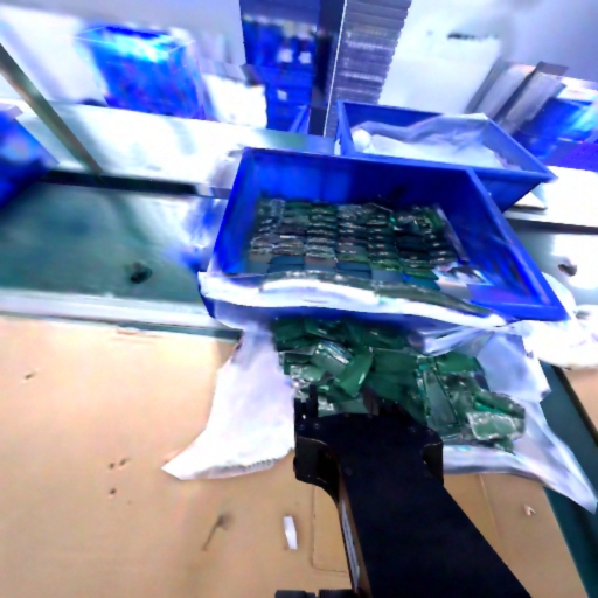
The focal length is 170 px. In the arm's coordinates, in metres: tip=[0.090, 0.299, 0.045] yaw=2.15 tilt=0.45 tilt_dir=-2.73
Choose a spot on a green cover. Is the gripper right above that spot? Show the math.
Green cover: at (432, 381)
Spot straight below the gripper: (317, 394)
Error right in the image ≈ 0.193 m
Error up in the image ≈ 0.026 m
Image right, in the arm's axes = (cos(yaw), sin(yaw)) = (cos(2.15), sin(2.15)) = (-0.547, 0.837)
Image up, in the arm's axes = (-sin(yaw), cos(yaw)) = (-0.837, -0.547)
Move = error right × image right + error up × image up = 0.193 × (-0.547, 0.837) + 0.026 × (-0.837, -0.547) = (-0.127, 0.147) m
New position = tip + move = (0.090, 0.299) + (-0.127, 0.147) = (-0.037, 0.446) m
Length of the move = √((-0.127)² + 0.147²) = 0.194 m
Lined up (within 0.02 m)? 0.194 ≥ 0.02, so no
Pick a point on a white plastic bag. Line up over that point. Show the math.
White plastic bag: at (262, 393)
Spot straight below the gripper: (317, 394)
Error right in the image ≈ -0.092 m
Error up in the image ≈ -0.002 m
Image right, in the arm's axes = (cos(yaw), sin(yaw)) = (cos(2.15), sin(2.15)) = (-0.547, 0.837)
Image up, in the arm's axes = (-sin(yaw), cos(yaw)) = (-0.837, -0.547)
Move = error right × image right + error up × image up = -0.092 × (-0.547, 0.837) + (-0.002) × (-0.837, -0.547) = (0.052, -0.076) m
New position = tip + move = (0.090, 0.299) + (0.052, -0.076) = (0.142, 0.223) m
Length of the move = √(0.052² + (-0.076)²) = 0.092 m
Lined up before the move (within 0.02 m)? 0.092 ≥ 0.02, so no
